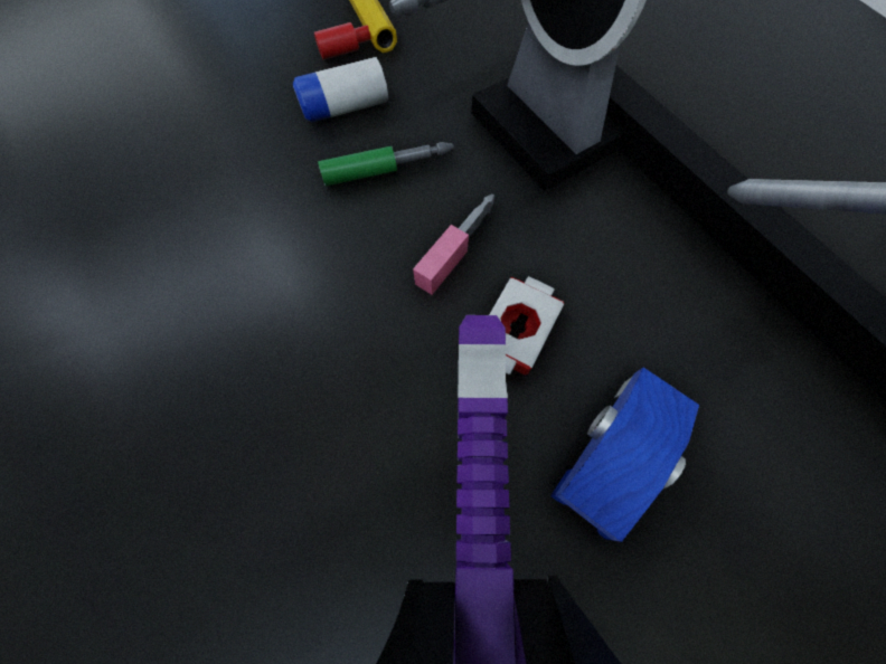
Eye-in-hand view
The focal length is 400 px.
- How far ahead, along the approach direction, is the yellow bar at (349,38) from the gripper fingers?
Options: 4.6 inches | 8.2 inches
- 8.2 inches
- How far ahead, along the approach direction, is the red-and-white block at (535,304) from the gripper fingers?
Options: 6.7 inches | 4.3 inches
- 4.3 inches
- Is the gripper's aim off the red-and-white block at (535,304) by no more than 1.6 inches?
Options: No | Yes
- No
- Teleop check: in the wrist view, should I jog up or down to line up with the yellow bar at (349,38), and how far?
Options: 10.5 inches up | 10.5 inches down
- 10.5 inches up
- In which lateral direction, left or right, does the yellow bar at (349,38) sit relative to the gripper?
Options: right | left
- left
